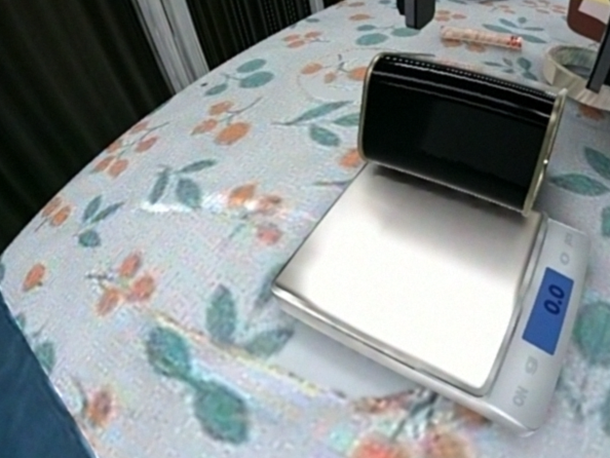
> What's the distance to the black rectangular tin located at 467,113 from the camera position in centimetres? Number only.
14.3
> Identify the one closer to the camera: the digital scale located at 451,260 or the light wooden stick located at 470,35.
digital scale
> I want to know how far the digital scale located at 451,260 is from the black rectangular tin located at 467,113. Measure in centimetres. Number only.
6.2
